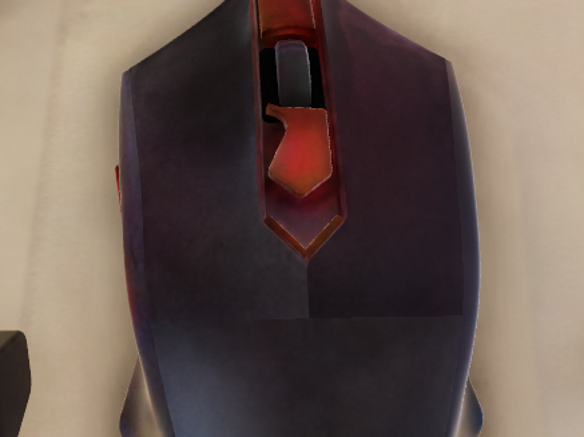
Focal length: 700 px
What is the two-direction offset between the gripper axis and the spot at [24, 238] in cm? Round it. left 6 cm, up 0 cm
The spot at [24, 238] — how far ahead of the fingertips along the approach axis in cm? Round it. about 5 cm
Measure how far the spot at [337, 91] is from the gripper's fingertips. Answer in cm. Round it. about 5 cm
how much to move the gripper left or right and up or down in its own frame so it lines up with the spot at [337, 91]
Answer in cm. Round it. right 1 cm, up 4 cm
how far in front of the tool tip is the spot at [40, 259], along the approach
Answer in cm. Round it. about 4 cm
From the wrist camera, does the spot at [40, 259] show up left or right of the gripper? left
